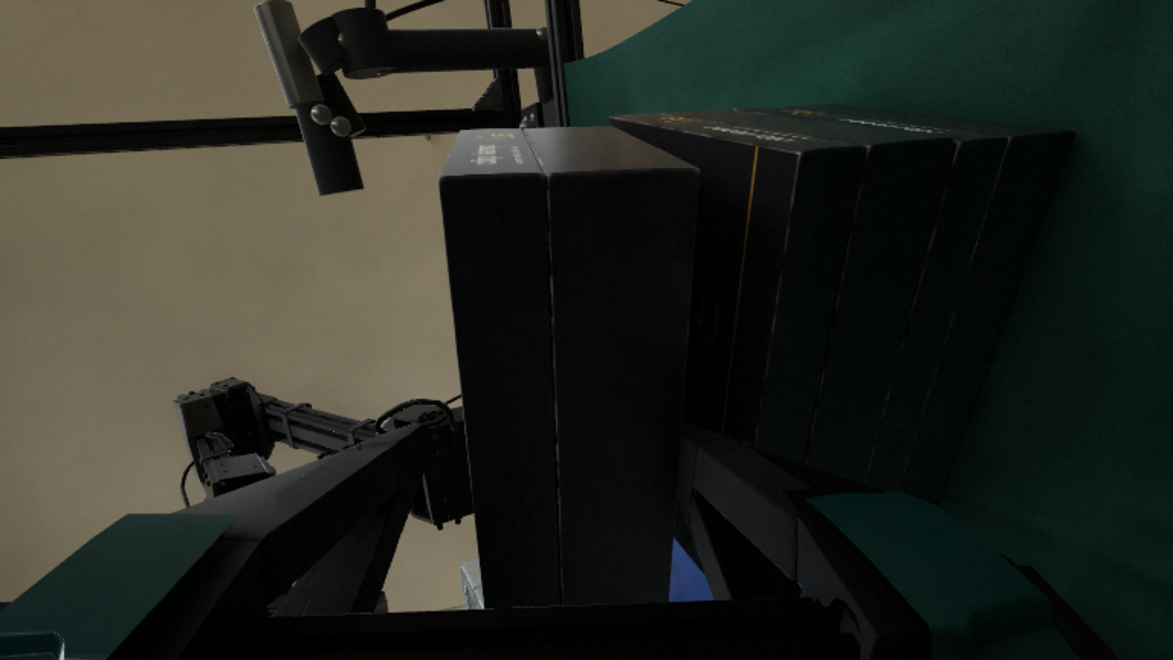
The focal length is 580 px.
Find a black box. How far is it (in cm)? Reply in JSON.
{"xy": [597, 509], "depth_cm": 14.6}
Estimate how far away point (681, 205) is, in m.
0.117
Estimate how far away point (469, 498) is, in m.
0.503
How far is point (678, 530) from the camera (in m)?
0.207
